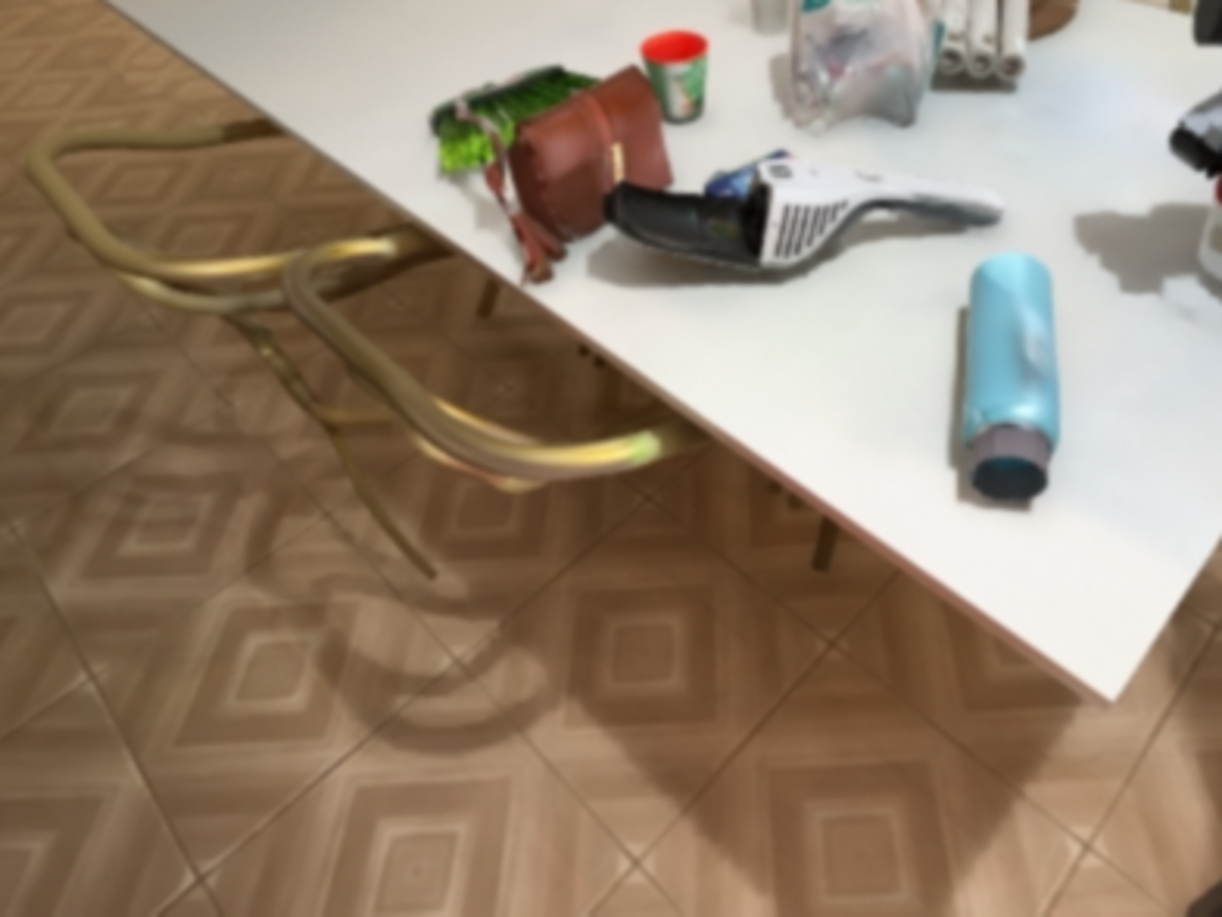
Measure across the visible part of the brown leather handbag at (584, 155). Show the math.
Actual size ≈ 20.8 cm
Edges: (492, 191), (660, 126)
Size in the image = √((660 - 492)² + (191 - 126)²) = 180 px
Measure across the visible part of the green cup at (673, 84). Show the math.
Actual size ≈ 12.1 cm
Edges: (673, 31), (673, 123)
Size in the image = 123 - 31 = 92 px
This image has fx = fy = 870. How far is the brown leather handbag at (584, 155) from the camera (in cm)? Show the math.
Depth = focal length · actual size / size in the image = 870 · 20.8 / 180 = 100.5 cm
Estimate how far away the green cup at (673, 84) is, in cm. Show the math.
Depth = focal length · actual size / size in the image = 870 · 12.1 / 92 = 114.4 cm
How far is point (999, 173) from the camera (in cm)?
101.5
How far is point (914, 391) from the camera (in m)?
0.782
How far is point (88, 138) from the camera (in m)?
1.279
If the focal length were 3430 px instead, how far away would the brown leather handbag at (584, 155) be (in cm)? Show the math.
Depth = focal length · actual size / size in the image = 3430 · 20.8 / 180 = 396.4 cm
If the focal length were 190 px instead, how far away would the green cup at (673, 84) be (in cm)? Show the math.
Depth = focal length · actual size / size in the image = 190 · 12.1 / 92 = 25.0 cm
